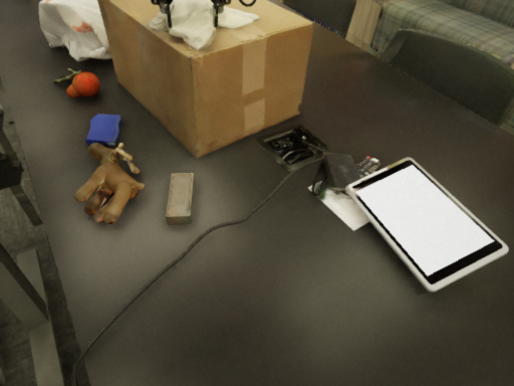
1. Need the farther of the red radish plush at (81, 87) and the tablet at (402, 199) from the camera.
The farther one is the red radish plush.
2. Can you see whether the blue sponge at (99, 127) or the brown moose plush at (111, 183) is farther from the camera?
The blue sponge is more distant.
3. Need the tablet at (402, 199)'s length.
Around 10.8 inches, longest side.
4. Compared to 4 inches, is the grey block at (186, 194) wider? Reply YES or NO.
NO
